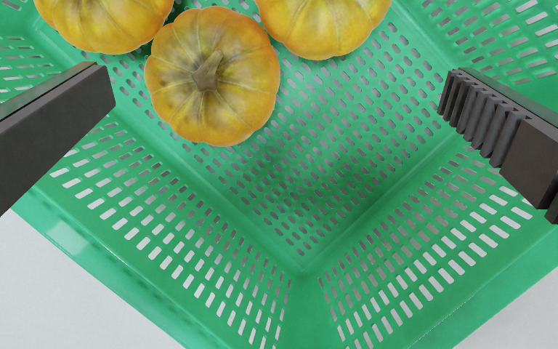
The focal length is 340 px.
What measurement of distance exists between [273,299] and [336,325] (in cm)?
4.3

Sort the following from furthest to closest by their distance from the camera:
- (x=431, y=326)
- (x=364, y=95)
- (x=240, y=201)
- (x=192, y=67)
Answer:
(x=240, y=201) > (x=364, y=95) > (x=192, y=67) > (x=431, y=326)

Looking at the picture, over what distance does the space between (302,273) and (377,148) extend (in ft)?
0.366

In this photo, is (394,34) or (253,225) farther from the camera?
(253,225)

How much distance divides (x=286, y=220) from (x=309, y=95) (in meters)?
0.094

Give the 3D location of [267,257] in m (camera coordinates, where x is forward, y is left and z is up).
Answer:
(0.254, 0.008, -0.062)

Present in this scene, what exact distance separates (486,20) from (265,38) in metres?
0.121

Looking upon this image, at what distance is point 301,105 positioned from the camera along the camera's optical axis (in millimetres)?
240

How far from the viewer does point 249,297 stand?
21.0 cm

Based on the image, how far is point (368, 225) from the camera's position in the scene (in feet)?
0.825

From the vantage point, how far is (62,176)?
0.173m

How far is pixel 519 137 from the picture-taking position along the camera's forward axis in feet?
0.212

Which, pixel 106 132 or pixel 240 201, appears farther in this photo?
pixel 240 201

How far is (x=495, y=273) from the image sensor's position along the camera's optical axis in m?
0.161

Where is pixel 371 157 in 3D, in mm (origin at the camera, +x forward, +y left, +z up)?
(247, -67, 12)

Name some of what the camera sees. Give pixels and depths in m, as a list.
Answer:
- orange pumpkin (230,90): 0.187 m
- green plastic basket (138,275): 0.166 m

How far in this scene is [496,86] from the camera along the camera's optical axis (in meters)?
0.079

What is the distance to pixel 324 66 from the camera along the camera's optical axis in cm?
23.4
